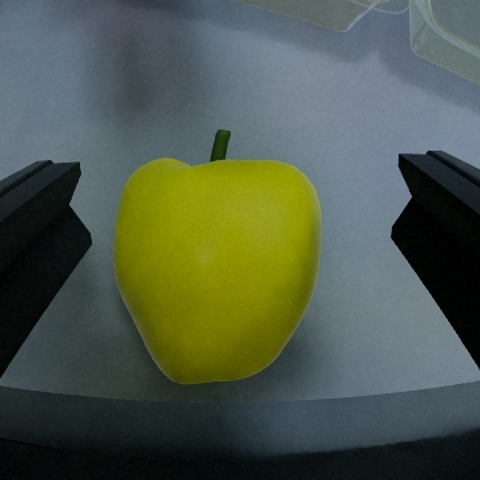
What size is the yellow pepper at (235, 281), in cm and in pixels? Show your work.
Real span ≈ 7.7 cm
Endpoints: (179, 161), (273, 361)
Span in pixels = √((273 - 179)² + (361 - 161)²) = 221 px
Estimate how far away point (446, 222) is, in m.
0.077
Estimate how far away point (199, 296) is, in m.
0.124
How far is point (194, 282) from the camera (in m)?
0.122
